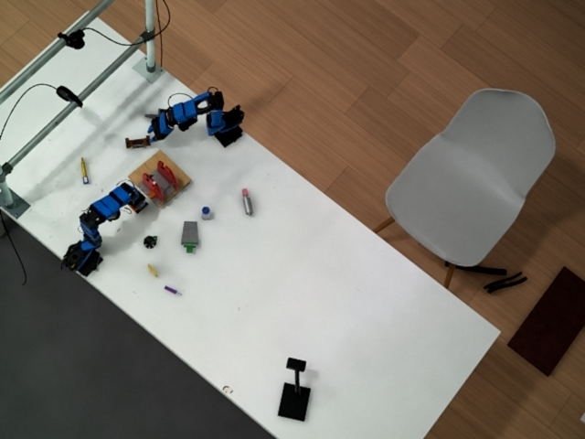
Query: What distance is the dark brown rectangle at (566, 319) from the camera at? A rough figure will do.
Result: 402 cm
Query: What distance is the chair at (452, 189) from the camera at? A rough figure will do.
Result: 371 cm
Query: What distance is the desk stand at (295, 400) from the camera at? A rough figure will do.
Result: 302 cm
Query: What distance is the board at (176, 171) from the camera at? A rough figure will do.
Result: 323 cm
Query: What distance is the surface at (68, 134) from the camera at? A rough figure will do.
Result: 327 cm
